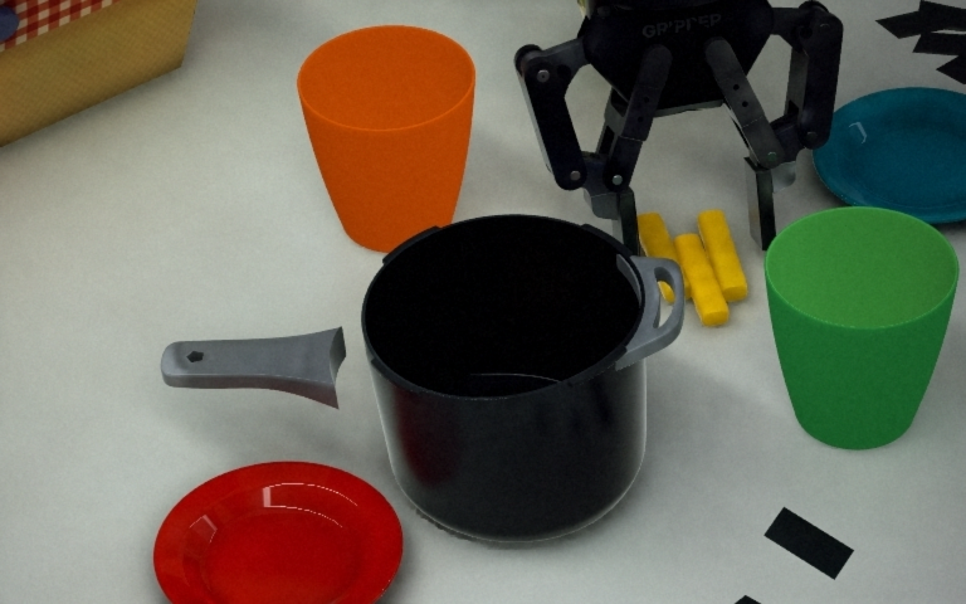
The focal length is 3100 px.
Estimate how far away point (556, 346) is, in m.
1.305
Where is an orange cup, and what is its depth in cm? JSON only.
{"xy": [396, 183], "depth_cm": 134.5}
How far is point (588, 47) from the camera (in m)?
1.310
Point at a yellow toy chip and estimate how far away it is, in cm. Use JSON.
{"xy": [698, 271], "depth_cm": 135.4}
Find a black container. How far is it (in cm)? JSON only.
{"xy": [557, 443], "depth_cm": 120.3}
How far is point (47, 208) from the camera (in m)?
1.421
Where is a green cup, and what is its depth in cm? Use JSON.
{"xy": [874, 279], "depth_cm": 128.9}
